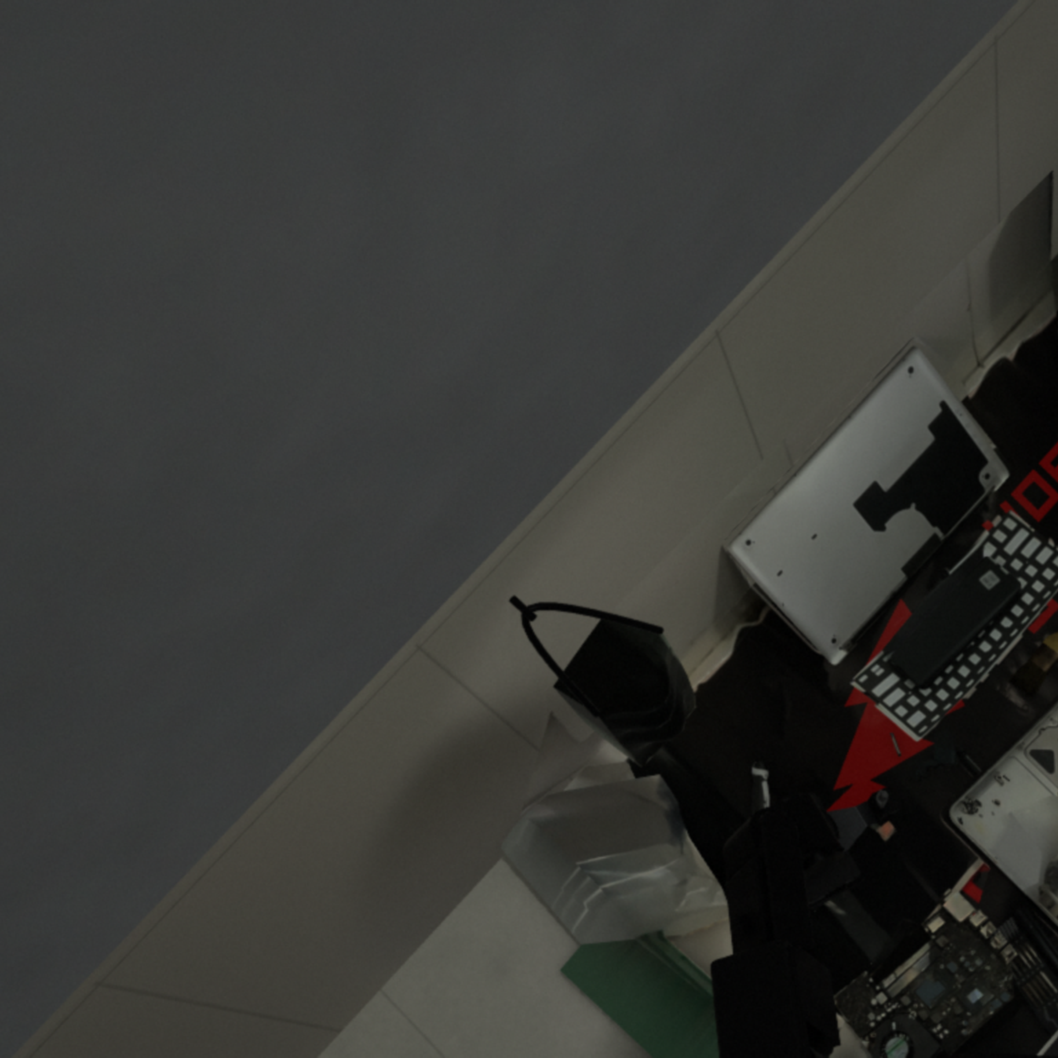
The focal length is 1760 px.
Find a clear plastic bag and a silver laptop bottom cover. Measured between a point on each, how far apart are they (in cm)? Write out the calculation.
Clear plastic bag: at (633, 869), depth: about 204.5 cm
Silver laptop bottom cover: at (816, 573), depth: about 209.2 cm
Gap across the image: about 40.6 cm
Depth gap = 209.2 - 204.5 = 4.7 cm
Straight-line distance = sqrt(gap across the image^2 + depth gap^2) = sqrt(40.6^2 + 4.7^2) = 40.9 cm
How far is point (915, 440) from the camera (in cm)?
210.9
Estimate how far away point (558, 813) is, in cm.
207.7
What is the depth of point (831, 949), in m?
2.02
